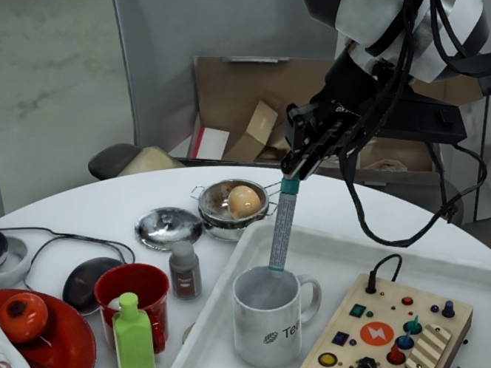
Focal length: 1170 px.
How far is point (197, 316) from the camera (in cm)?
150.7
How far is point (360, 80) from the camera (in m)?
1.241
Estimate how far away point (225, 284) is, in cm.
150.7
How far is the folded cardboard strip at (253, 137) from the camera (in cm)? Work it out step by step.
True span ~ 4.0 cm
Edge pixels: (245, 132), (265, 145)
Span in pixels = sqrt((265 - 245)**2 + (145 - 132)**2) = 24 px
Depth = focal length * true span / span in pixels = 1170 * 4.0 / 24 = 195.0 cm
